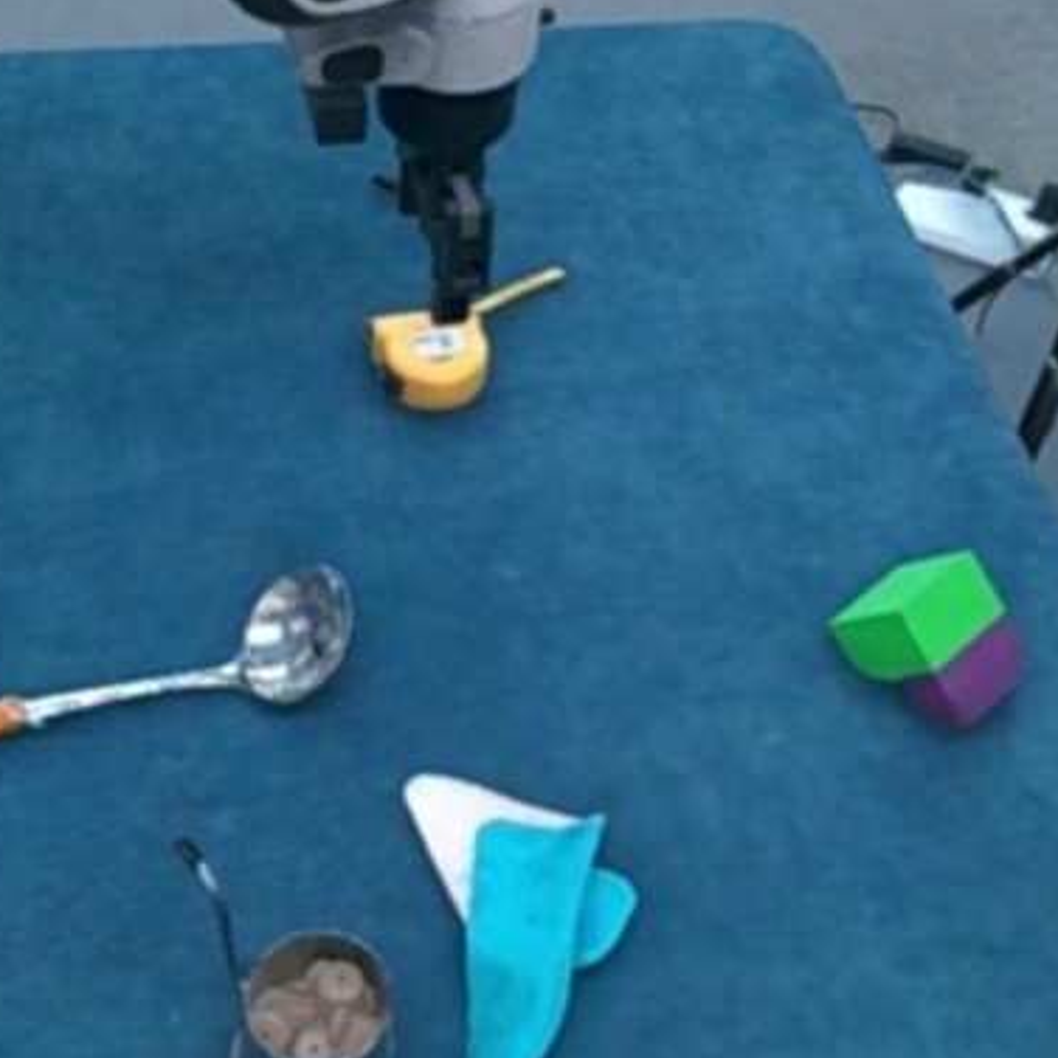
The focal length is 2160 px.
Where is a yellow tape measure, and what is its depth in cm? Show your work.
Pixel: (400, 355)
Edges: (374, 361), (486, 361)
Apparent size = 486 - 374 = 112 px
Real size ≈ 6.9 cm
Distance = focal length × real size / apparent size = 2160 × 6.9 / 112 = 133.1 cm
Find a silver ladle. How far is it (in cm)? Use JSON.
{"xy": [285, 614], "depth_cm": 115.4}
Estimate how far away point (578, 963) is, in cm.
102.9
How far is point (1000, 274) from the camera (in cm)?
218.5
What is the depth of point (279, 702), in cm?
111.2
